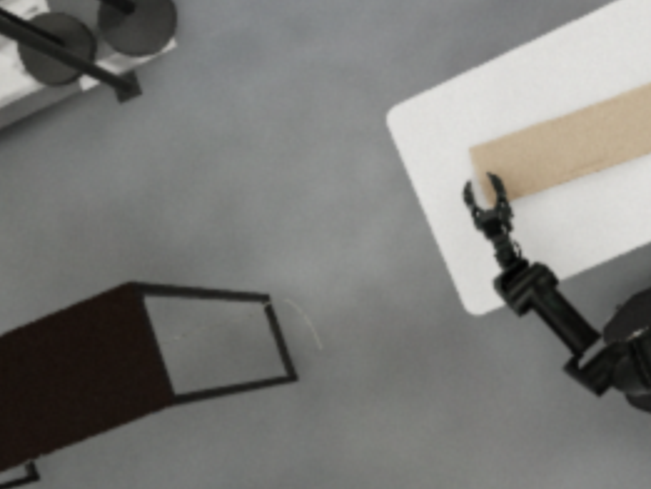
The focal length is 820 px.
estimated 3D distance, pixel (103, 175) to the post at (145, 16) = 2 feet
the post at (145, 16) camera depth = 11 feet
pixel (337, 158) depth (from camera) = 10 feet
more distant: pixel (61, 323) or pixel (502, 487) = pixel (502, 487)
depth order pixel (128, 333) vs pixel (103, 175) - farther = pixel (103, 175)
